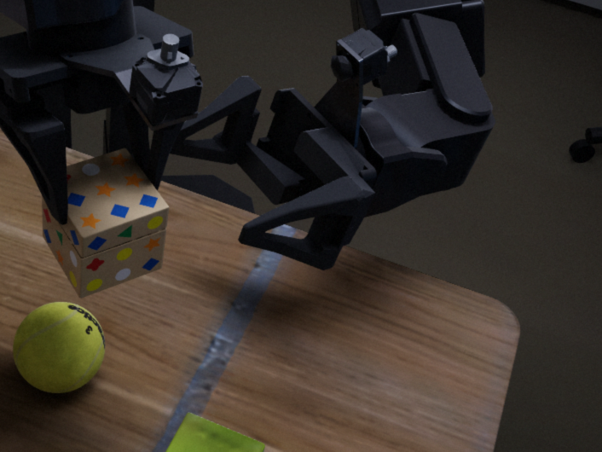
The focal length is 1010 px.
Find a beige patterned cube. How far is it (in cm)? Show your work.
Pixel: (107, 194)
Edges: (83, 161), (127, 281)
Size in pixels = √((127 − 83)² + (281 − 161)²) = 128 px
True size ≈ 7.6 cm
Depth = focal length × true size / size in pixels = 1010 × 7.6 / 128 = 60.0 cm
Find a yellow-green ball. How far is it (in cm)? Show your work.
Pixel: (70, 357)
Edges: (12, 347), (104, 347)
Size in pixels = 104 − 12 = 92 px
True size ≈ 6.3 cm
Depth = focal length × true size / size in pixels = 1010 × 6.3 / 92 = 69.2 cm
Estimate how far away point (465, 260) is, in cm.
212.8
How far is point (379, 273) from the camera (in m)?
0.87
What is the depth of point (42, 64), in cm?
50.7
